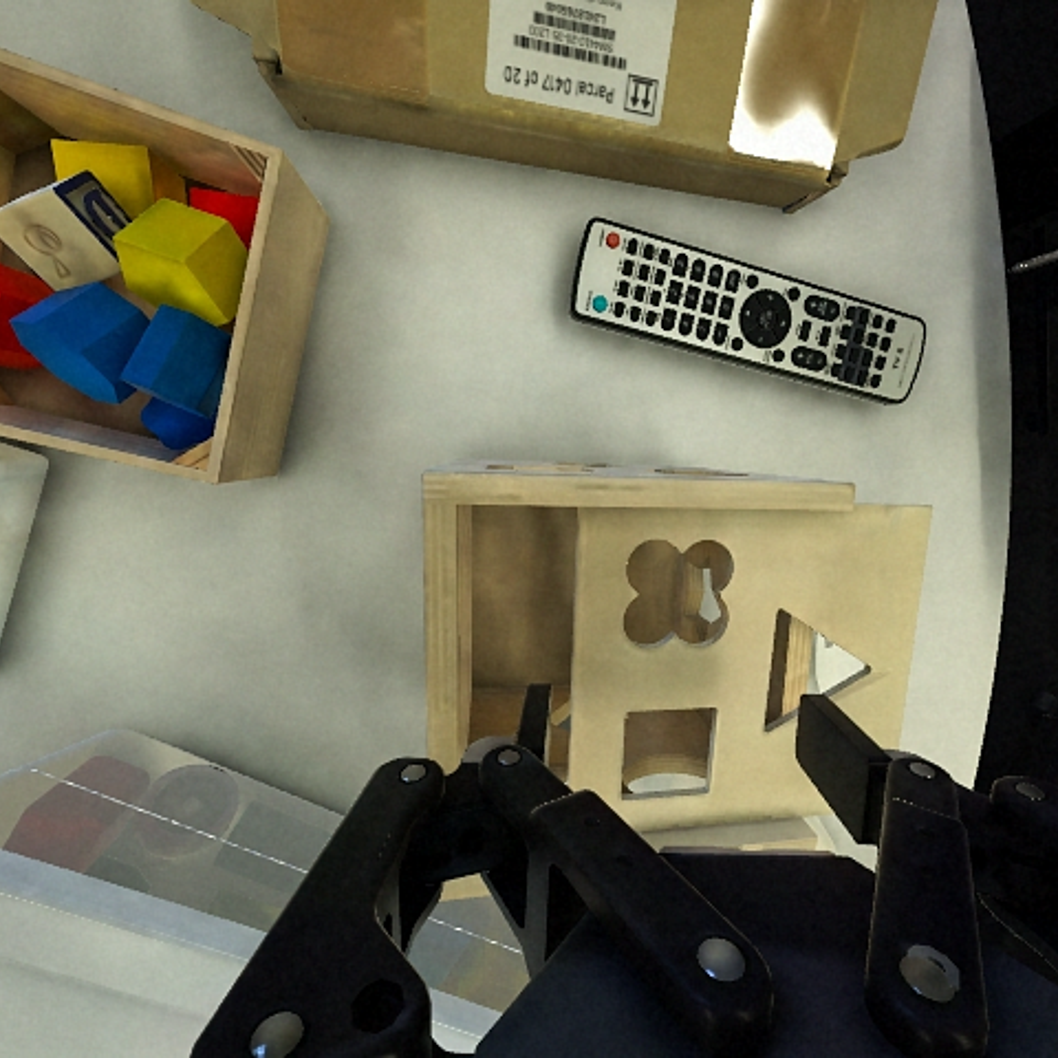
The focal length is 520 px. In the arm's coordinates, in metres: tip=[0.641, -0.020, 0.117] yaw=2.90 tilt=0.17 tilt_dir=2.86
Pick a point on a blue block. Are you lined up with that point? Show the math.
Blue block: pixel (195, 353)
Where the gripper would land: (651, 676)
Offset right in the image ≈ -0.172 m
Offset up in the image ≈ 0.110 m
Image right, in the arm's axes = (cos(yaw), sin(yaw)) = (cos(2.90), sin(2.90)) = (-0.971, 0.239)
Image up, in the arm's axes = (-sin(yaw), cos(yaw)) = (-0.239, -0.971)
Move = offset right * image right + offset up * image up = -0.172 * (-0.971, 0.239) + 0.110 * (-0.239, -0.971) = (0.141, -0.148) m
Target = tip + move = (0.641, -0.020) + (0.141, -0.148) = (0.782, -0.168) m
Distance to move = sqrt(0.141^2 + (-0.148)^2) = 0.204 m
Lined up (within 0.02 m)? 0.204 >= 0.02, so no
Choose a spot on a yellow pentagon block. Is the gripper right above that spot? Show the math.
Yellow pentagon block: pixel (192, 278)
Where the gripper would land: (651, 676)
Offset right in the image ≈ -0.166 m
Offset up in the image ≈ 0.135 m
Image right, in the arm's axes = (cos(yaw), sin(yaw)) = (cos(2.90), sin(2.90)) = (-0.971, 0.239)
Image up, in the arm's axes = (-sin(yaw), cos(yaw)) = (-0.239, -0.971)
Move = offset right * image right + offset up * image up = -0.166 * (-0.971, 0.239) + 0.135 * (-0.239, -0.971) = (0.129, -0.171) m
Target = tip + move = (0.641, -0.020) + (0.129, -0.171) = (0.770, -0.191) m
Distance to move = sqrt(0.129^2 + (-0.171)^2) = 0.214 m
Lined up (within 0.02 m)? 0.214 >= 0.02, so no
